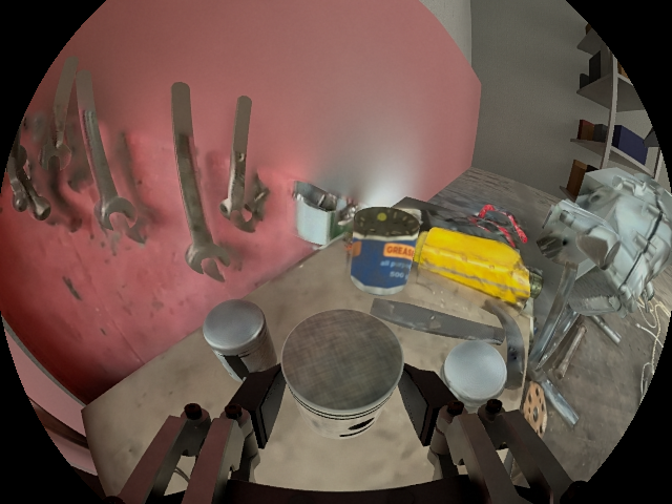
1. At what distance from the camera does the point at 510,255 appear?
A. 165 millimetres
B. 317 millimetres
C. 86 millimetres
B
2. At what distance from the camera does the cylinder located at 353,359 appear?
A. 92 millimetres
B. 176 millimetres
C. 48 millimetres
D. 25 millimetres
A
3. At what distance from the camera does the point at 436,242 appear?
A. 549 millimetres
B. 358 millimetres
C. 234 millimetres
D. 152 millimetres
B
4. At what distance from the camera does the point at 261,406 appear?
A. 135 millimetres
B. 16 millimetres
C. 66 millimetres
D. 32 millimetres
C
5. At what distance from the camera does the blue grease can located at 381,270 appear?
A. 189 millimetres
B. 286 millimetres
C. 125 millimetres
B
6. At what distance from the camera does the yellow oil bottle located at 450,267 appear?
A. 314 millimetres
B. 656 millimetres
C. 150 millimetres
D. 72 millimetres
A
